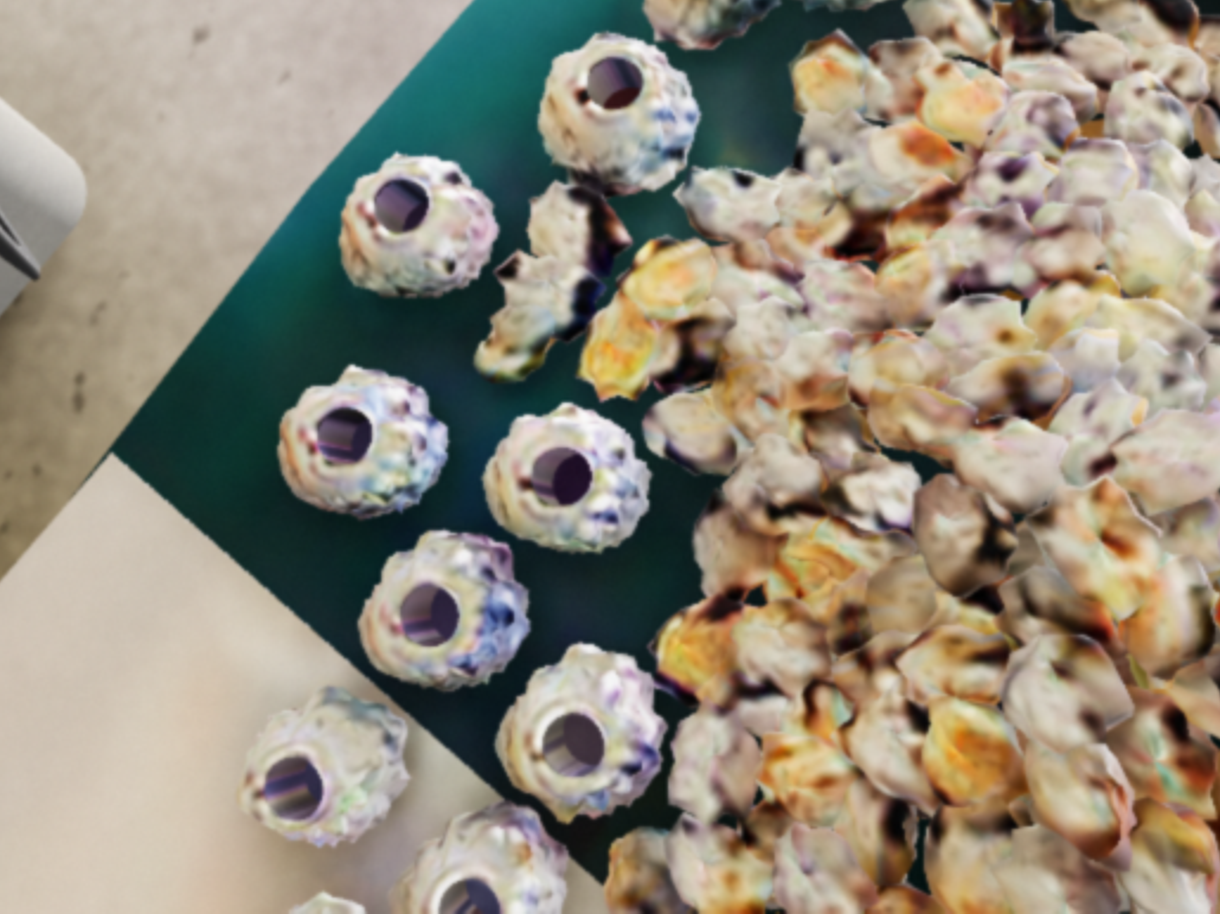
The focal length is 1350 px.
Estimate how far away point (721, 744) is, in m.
0.320
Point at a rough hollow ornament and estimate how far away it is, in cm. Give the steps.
Position in the image: (302, 792)
Edges: (282, 835), (369, 701)
Apparent size = sqrt((369 - 282)^2 + (835 - 701)^2) = 160 px
Real size ≈ 3.9 cm
Depth = focal length * real size / apparent size = 1350 * 3.9 / 160 = 32.9 cm
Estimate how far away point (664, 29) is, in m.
0.370
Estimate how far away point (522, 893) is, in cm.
31.1
